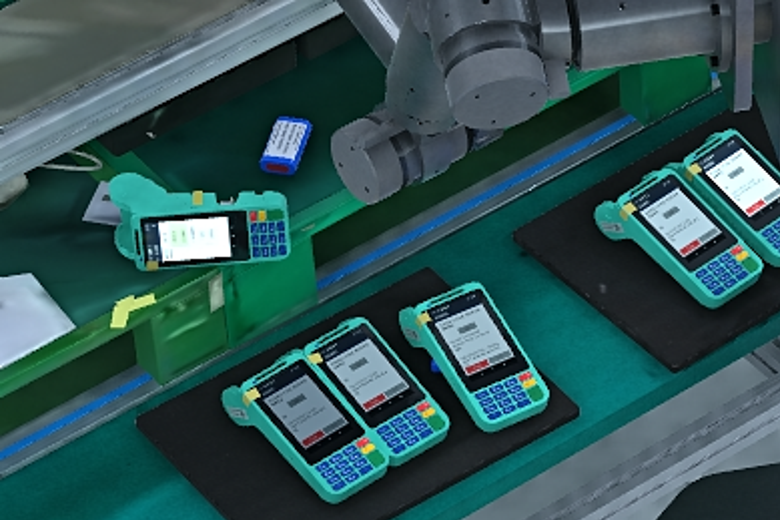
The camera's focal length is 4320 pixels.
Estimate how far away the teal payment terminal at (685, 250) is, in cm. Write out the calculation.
Physical size: about 15.4 cm
Endpoints: (628, 190), (731, 297)
Size in pixels = sqrt((731 - 628)^2 + (297 - 190)^2) = 149 px
Depth = focal length * physical size / size in pixels = 4320 * 15.4 / 149 = 446.5 cm
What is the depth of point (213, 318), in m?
4.201
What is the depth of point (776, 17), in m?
3.666
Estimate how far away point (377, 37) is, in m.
3.986
